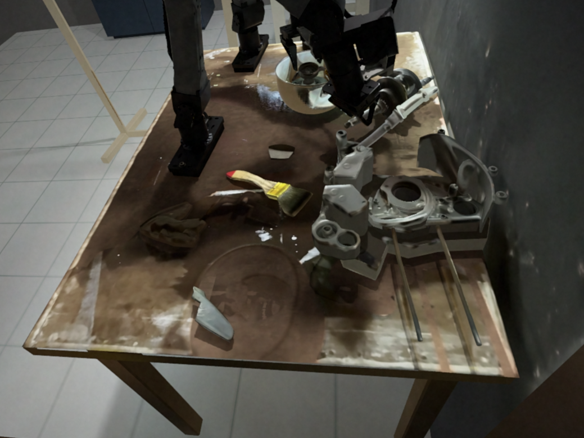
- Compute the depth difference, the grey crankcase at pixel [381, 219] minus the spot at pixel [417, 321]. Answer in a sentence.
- The grey crankcase at pixel [381, 219] sits 0.111 m further back.
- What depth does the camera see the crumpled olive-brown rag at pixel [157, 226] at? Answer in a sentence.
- The depth is 0.718 m.
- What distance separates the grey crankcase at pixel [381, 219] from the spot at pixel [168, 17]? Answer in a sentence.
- It comes to 0.501 m.
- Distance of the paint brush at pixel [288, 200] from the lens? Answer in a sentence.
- The camera is 0.742 m from the paint brush at pixel [288, 200].
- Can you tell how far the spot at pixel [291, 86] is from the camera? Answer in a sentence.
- I'd estimate 0.897 m.
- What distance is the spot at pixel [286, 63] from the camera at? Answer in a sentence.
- The depth is 0.990 m.
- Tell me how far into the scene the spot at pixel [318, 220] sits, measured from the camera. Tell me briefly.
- Estimated at 0.621 m.
